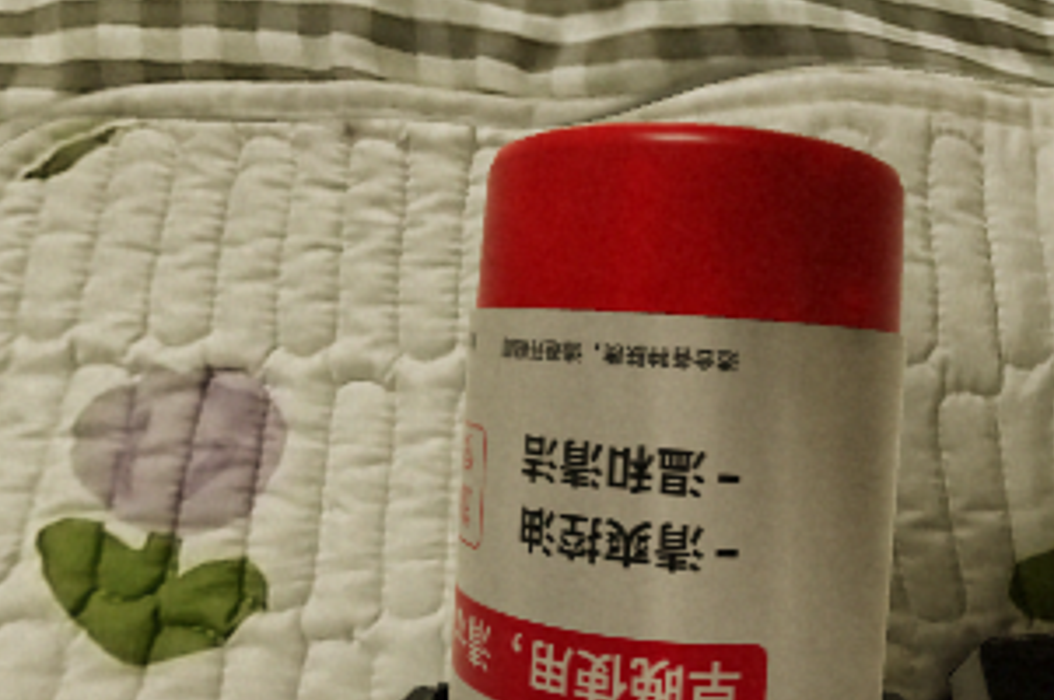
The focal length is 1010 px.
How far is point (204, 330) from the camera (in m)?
0.252
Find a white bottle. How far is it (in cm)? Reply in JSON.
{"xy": [590, 631], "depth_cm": 6.9}
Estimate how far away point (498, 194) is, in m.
0.076
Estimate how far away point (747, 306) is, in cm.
6.7
